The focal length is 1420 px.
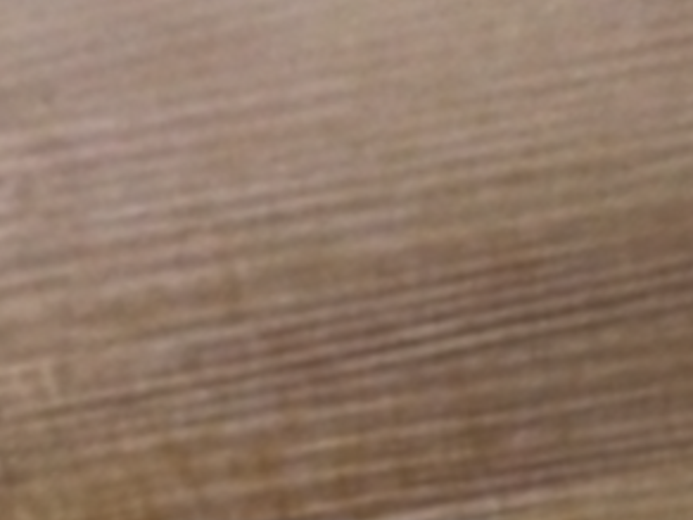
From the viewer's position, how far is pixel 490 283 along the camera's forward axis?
0.730ft

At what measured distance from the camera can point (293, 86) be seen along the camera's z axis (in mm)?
216

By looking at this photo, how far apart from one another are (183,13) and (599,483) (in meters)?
0.10

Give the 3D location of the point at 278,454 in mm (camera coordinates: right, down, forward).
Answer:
(-11, 32, 231)

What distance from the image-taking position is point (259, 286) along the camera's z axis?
224mm

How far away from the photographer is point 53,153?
21.9 centimetres

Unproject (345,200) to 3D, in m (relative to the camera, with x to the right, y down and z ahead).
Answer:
(0.000, -0.009, 0.220)

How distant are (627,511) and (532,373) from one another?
2.9 centimetres

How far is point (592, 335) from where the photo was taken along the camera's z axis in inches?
8.83

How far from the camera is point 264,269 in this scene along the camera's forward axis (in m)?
0.22

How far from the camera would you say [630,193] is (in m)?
0.22

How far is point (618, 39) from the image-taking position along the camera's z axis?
0.697 ft

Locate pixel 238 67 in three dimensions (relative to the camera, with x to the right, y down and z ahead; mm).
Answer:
(-16, -29, 215)

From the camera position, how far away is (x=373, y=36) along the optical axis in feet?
0.70

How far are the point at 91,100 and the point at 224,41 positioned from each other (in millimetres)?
22

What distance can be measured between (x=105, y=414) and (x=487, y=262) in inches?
2.61

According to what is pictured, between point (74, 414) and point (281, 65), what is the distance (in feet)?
0.22
